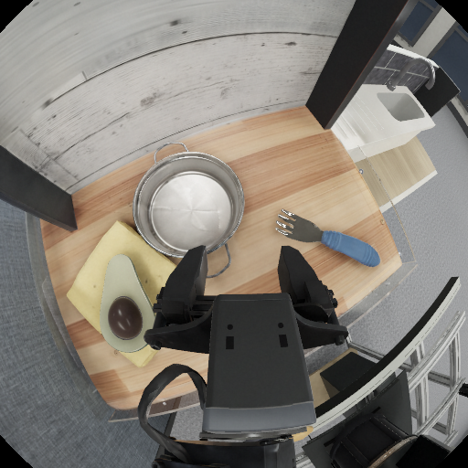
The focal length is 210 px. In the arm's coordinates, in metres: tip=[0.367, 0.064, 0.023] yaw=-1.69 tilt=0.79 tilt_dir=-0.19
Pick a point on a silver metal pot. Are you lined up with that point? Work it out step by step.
Silver metal pot: at (185, 184)
Spot straight below the gripper: (236, 263)
Offset right in the picture ~ -0.053 m
Offset up in the picture ~ 0.079 m
Picture right, in the arm's axes = (cos(yaw), sin(yaw)) = (cos(-1.69), sin(-1.69)) = (-0.119, -0.993)
Picture up, in the arm's axes = (-sin(yaw), cos(yaw)) = (0.993, -0.119)
Move = offset right * picture right + offset up * picture up = -0.053 * (-0.119, -0.993) + 0.079 * (0.993, -0.119) = (0.085, 0.043) m
Goal = tip + move = (0.367, 0.064) + (0.085, 0.043) = (0.452, 0.107) m
Distance to move = sqrt(0.085**2 + 0.043**2) = 0.095 m
Lined up (within 0.02 m)? 0.095 >= 0.02, so no
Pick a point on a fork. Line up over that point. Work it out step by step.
Fork: at (346, 245)
Spot straight below the gripper: (236, 263)
Offset right in the picture ~ 0.111 m
Offset up in the picture ~ 0.015 m
Picture right, in the arm's axes = (cos(yaw), sin(yaw)) = (cos(-1.69), sin(-1.69)) = (-0.119, -0.993)
Picture up, in the arm's axes = (-sin(yaw), cos(yaw)) = (0.993, -0.119)
Move = offset right * picture right + offset up * picture up = 0.111 * (-0.119, -0.993) + 0.015 * (0.993, -0.119) = (0.002, -0.112) m
Goal = tip + move = (0.367, 0.064) + (0.002, -0.112) = (0.369, -0.048) m
Distance to move = sqrt(0.002**2 + (-0.112)**2) = 0.112 m
Lined up already (within 0.02 m)? 0.112 >= 0.02, so no
